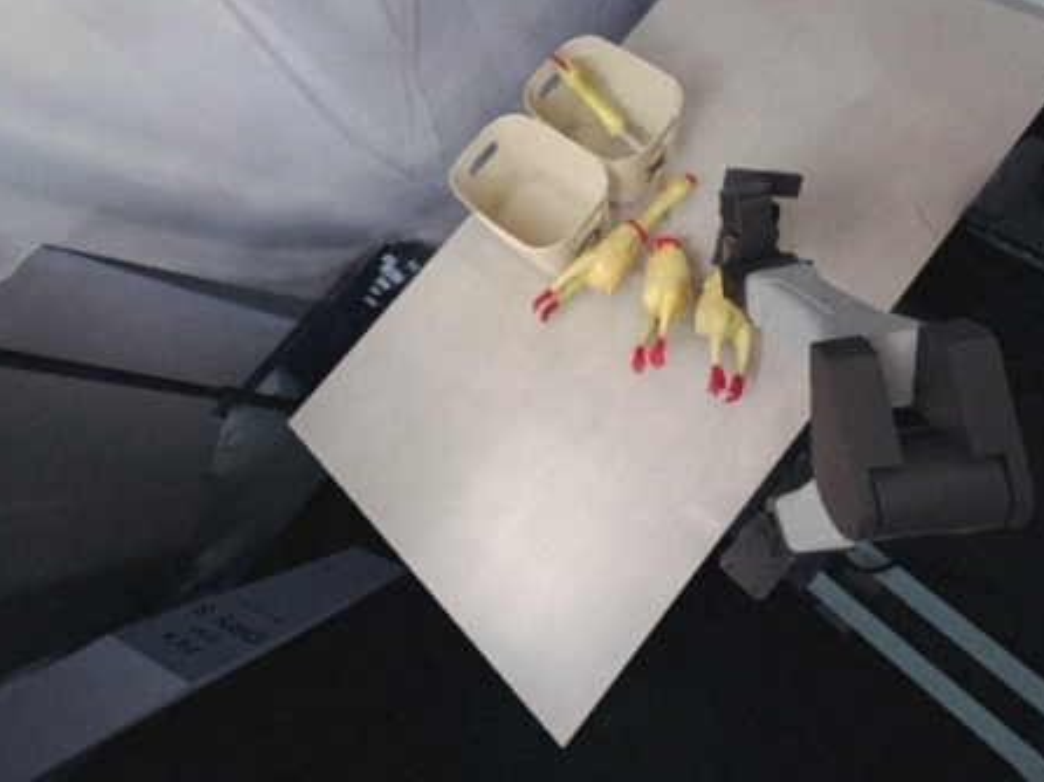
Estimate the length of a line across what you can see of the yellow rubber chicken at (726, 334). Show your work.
Physical size ≈ 8.4 cm
Opposite edges: (698, 334), (753, 334)
Apparent size = 753 - 698 = 55 px
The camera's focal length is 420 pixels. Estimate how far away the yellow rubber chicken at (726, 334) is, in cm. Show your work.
Depth = focal length · physical size / apparent size = 420 · 8.4 / 55 = 64.1 cm
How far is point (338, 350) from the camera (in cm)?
96.6
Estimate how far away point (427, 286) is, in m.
0.82
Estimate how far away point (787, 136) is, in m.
0.76
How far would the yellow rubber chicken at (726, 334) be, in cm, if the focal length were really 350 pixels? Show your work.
Depth = focal length · physical size / apparent size = 350 · 8.4 / 55 = 53.5 cm
